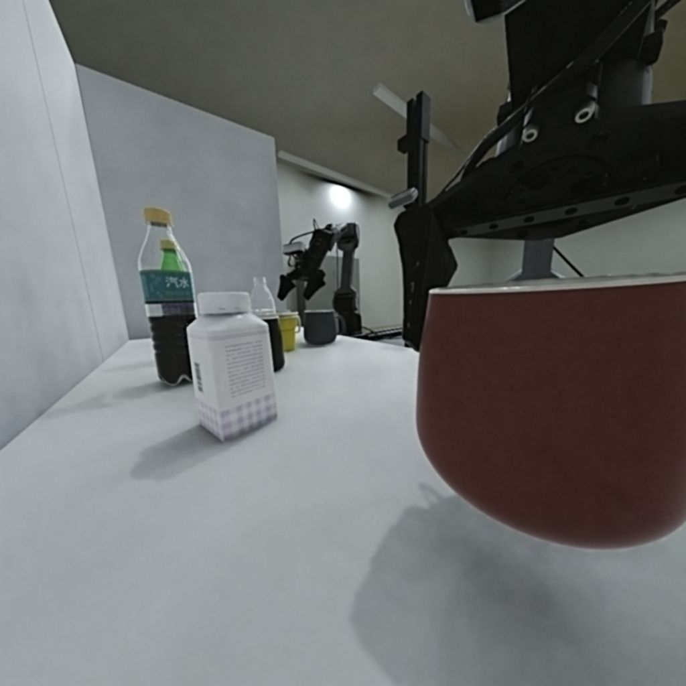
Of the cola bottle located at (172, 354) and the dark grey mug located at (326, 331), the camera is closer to the cola bottle.
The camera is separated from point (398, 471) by 160 millimeters.
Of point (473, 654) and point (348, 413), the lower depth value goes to point (473, 654).
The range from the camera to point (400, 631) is 83 millimeters.
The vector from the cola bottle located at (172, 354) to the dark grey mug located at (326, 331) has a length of 338 millimeters.
